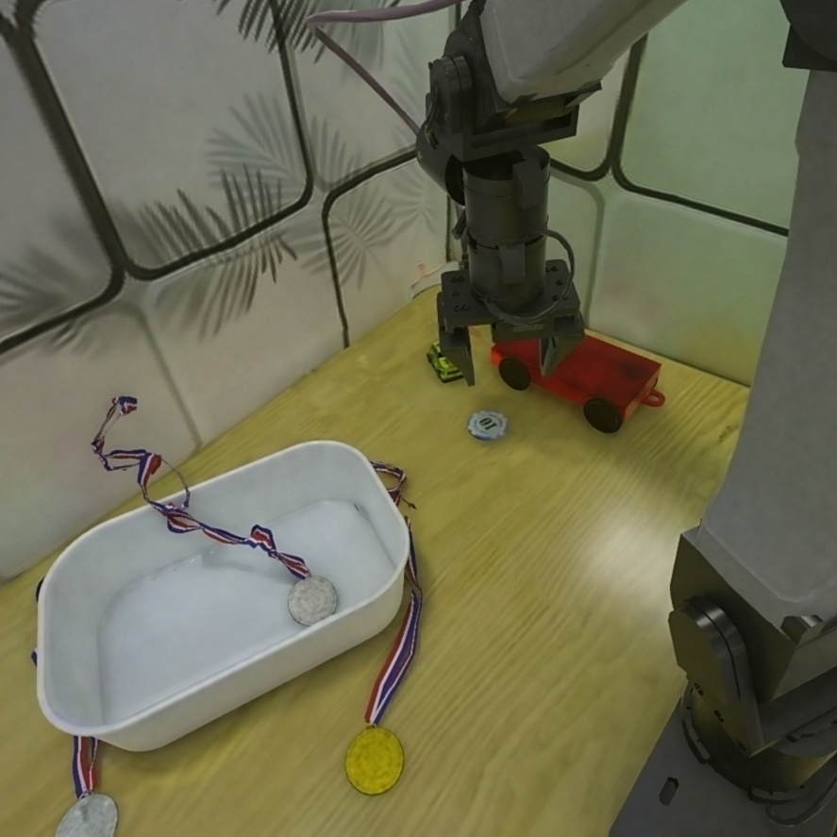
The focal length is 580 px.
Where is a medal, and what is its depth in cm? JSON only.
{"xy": [309, 596], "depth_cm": 43.7}
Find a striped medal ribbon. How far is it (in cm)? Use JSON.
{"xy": [410, 625], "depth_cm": 42.2}
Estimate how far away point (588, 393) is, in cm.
54.4
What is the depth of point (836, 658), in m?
0.25
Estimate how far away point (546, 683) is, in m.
0.39
